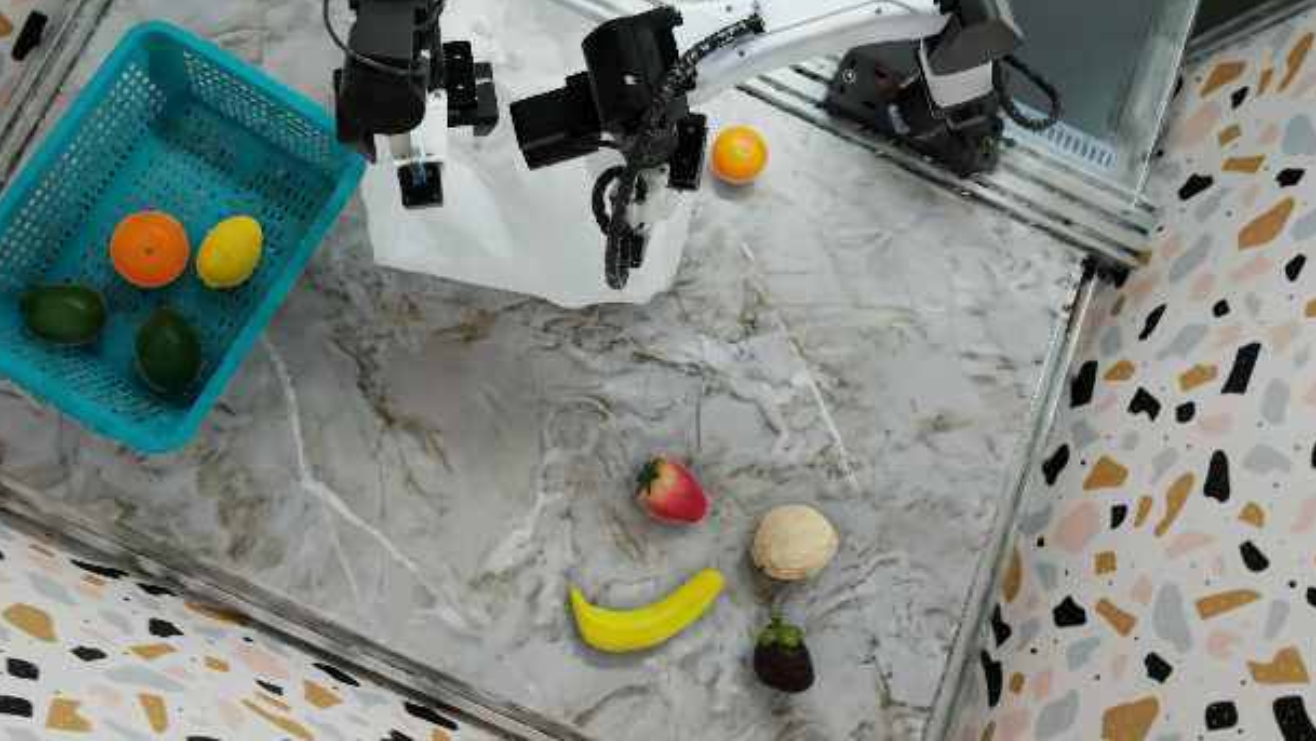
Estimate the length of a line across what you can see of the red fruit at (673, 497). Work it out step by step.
Actual size ≈ 7.6 cm
Edges: (644, 468), (697, 521)
Size in the image = sqrt((697 - 644)^2 + (521 - 468)^2) = 75 px
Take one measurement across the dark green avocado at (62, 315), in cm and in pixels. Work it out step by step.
Actual size ≈ 6.0 cm
Edges: (62, 283), (62, 345)
Size in the image = 345 - 283 = 62 px
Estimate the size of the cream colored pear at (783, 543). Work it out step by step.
Actual size ≈ 7.9 cm
Edges: (754, 543), (835, 543)
Size in the image = 835 - 754 = 81 px
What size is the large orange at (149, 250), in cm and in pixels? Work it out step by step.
Actual size ≈ 7.3 cm
Edges: (149, 212), (149, 286)
Size in the image = 286 - 212 = 74 px
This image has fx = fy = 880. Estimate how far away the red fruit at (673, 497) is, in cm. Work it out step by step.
Distance = focal length * actual size / size in the image = 880 * 7.6 / 75 = 89.2 cm
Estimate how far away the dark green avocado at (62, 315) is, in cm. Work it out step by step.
Distance = focal length * actual size / size in the image = 880 * 6.0 / 62 = 85.2 cm
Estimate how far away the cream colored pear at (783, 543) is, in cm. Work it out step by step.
Distance = focal length * actual size / size in the image = 880 * 7.9 / 81 = 85.8 cm
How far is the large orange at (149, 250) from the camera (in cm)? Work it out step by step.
Distance = focal length * actual size / size in the image = 880 * 7.3 / 74 = 86.8 cm
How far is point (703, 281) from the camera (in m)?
0.969
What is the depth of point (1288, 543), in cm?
72.5
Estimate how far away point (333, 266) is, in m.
0.929
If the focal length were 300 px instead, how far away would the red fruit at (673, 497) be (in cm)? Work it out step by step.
Distance = focal length * actual size / size in the image = 300 * 7.6 / 75 = 30.4 cm
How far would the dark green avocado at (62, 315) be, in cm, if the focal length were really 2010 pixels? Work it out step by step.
Distance = focal length * actual size / size in the image = 2010 * 6.0 / 62 = 194.5 cm
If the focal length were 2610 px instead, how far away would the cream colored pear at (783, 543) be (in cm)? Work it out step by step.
Distance = focal length * actual size / size in the image = 2610 * 7.9 / 81 = 254.6 cm
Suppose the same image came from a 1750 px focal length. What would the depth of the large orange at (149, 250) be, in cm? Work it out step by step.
Distance = focal length * actual size / size in the image = 1750 * 7.3 / 74 = 172.6 cm
